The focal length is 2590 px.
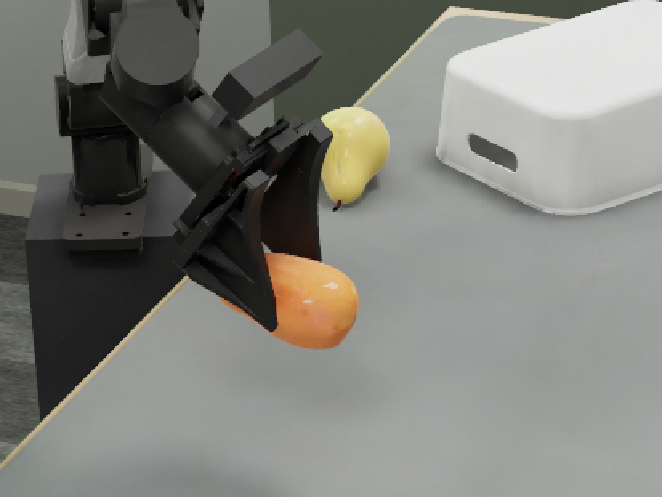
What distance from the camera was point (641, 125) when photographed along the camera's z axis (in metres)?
2.262

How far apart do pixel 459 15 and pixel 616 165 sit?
49.6cm

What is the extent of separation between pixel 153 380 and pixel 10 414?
159.3cm

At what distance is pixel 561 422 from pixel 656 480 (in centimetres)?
10.4

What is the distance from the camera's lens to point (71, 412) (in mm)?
1963

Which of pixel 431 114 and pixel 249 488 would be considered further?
pixel 431 114

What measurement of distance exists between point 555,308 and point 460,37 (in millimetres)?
608

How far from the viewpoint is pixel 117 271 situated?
7.407 feet

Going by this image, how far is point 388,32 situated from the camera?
123.71 inches

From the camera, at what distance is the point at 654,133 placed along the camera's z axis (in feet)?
7.456

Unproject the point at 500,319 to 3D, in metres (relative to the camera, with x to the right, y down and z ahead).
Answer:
(0.136, 0.057, 2.081)

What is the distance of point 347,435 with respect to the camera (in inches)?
75.65

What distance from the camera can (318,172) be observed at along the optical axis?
1.831m

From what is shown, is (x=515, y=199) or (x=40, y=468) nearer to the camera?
(x=40, y=468)

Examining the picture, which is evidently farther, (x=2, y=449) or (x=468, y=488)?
(x=2, y=449)

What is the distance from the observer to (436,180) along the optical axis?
2327 mm

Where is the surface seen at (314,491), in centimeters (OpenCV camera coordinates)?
(-1.1, 17.3, 185.1)

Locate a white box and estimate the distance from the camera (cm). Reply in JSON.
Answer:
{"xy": [597, 71], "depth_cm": 230.0}
